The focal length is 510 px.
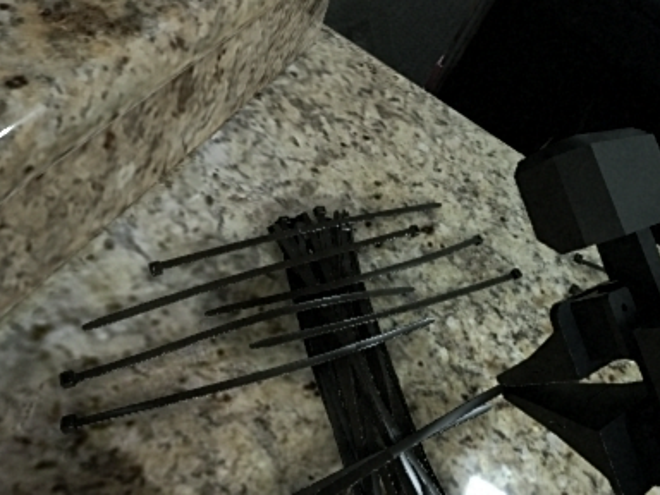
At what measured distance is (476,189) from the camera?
0.385 m

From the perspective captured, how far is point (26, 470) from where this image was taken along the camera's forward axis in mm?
227

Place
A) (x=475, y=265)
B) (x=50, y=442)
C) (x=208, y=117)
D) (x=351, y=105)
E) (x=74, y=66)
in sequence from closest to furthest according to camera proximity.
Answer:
(x=74, y=66) < (x=50, y=442) < (x=208, y=117) < (x=475, y=265) < (x=351, y=105)

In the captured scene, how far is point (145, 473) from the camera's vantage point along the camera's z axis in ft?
0.778

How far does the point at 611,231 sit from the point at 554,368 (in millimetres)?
61

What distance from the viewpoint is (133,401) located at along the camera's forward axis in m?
0.251

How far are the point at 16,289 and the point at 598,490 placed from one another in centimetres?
33.4

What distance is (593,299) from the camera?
179 millimetres

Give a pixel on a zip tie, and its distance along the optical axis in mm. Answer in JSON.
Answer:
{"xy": [378, 461], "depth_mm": 208}

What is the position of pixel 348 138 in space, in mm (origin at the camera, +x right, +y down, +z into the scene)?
(14, -81, 375)

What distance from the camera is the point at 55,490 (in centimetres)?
22.6

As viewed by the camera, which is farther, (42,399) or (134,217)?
(134,217)

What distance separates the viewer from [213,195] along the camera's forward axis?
1.050 feet

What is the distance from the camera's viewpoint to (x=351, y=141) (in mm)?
374

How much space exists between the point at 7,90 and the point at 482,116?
1.644 meters

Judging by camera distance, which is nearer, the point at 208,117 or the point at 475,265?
the point at 208,117

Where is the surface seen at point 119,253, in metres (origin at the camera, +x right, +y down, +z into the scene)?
(-0.115, 0.003, 0.286)

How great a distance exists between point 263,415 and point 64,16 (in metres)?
0.198
